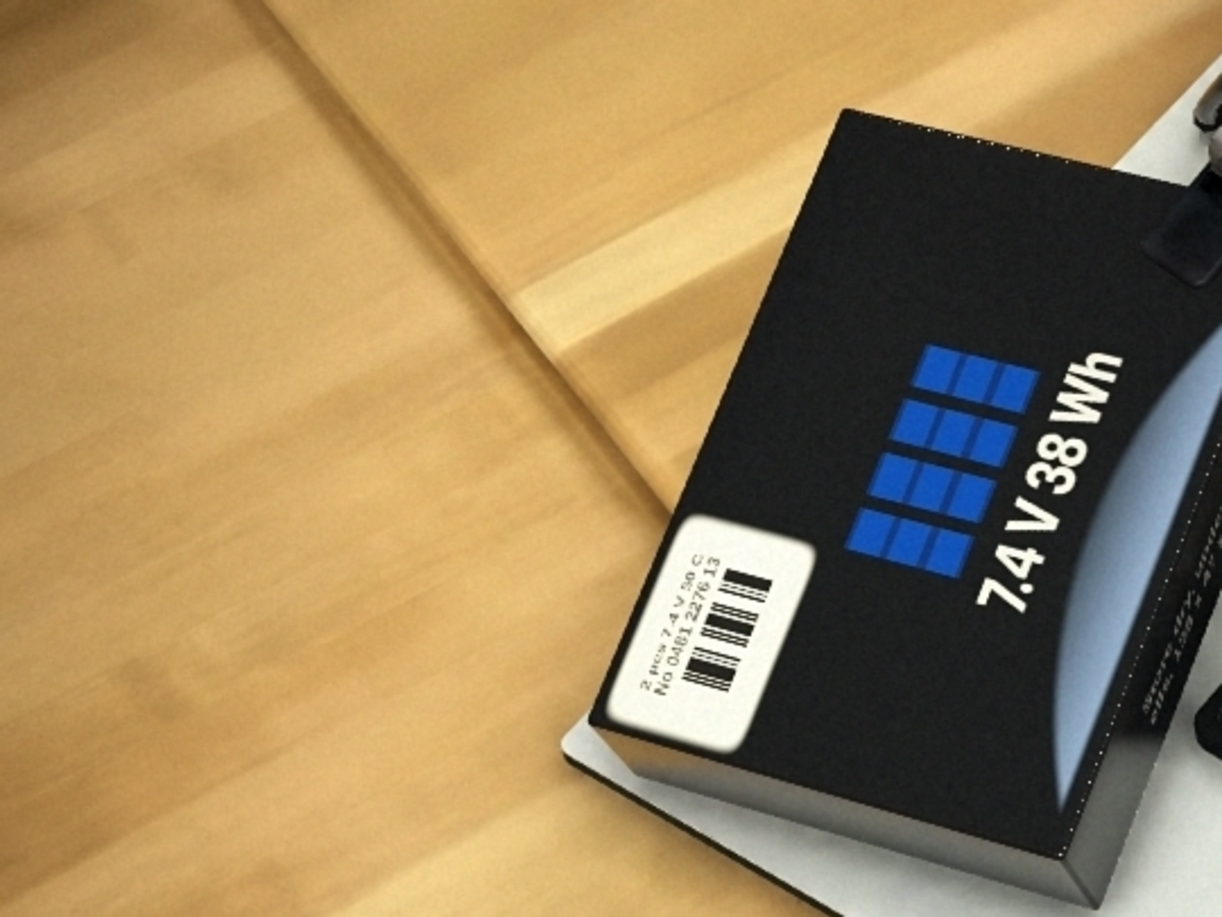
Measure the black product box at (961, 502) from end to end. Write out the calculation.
Physical size ≈ 17.8 cm
Endpoints: (835, 835), (1090, 165)
Apparent size = √((1090 - 835)² + (835 - 165)²) = 717 px
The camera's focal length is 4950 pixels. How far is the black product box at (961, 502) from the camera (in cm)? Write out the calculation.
Depth = focal length · physical size / apparent size = 4950 · 17.8 / 717 = 122.9 cm
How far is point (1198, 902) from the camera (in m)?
1.188
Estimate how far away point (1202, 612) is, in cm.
120.1
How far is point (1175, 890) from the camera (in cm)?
119.1
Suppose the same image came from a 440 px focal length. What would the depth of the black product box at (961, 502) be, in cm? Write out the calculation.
Depth = focal length · physical size / apparent size = 440 · 17.8 / 717 = 10.9 cm
